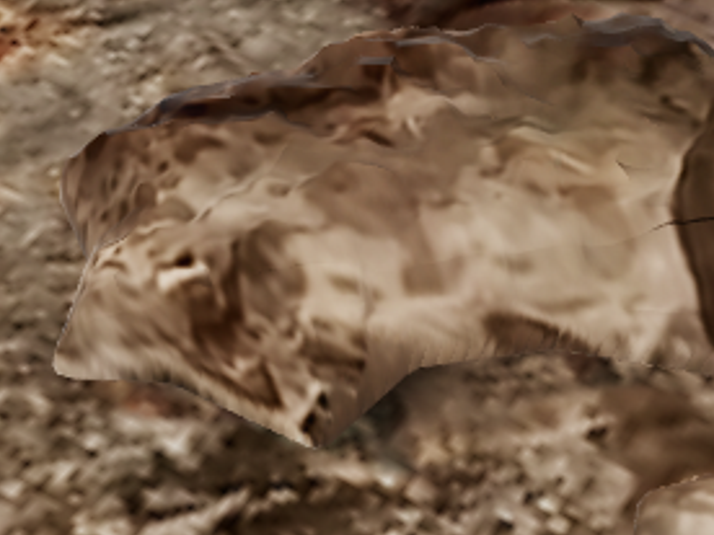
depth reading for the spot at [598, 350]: 63.0 centimeters.
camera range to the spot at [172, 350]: 60.4 centimeters.
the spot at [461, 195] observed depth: 61.2 centimeters.
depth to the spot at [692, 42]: 65.2 centimeters.
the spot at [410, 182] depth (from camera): 61.3 centimeters.
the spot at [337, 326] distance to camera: 59.2 centimeters.
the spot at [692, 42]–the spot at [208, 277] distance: 18.7 centimeters.
